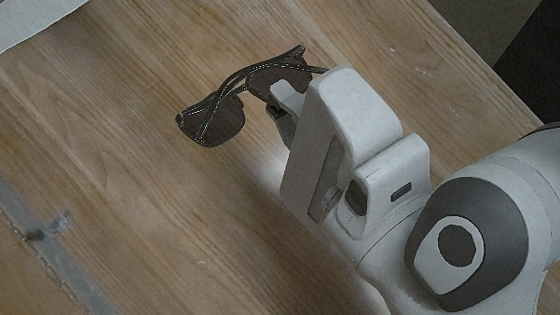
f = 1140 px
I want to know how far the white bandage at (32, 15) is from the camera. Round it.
119 centimeters
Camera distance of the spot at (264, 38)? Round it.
120 centimeters
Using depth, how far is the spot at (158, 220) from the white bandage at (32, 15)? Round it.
26 centimeters
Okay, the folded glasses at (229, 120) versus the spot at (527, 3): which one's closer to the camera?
The folded glasses at (229, 120)
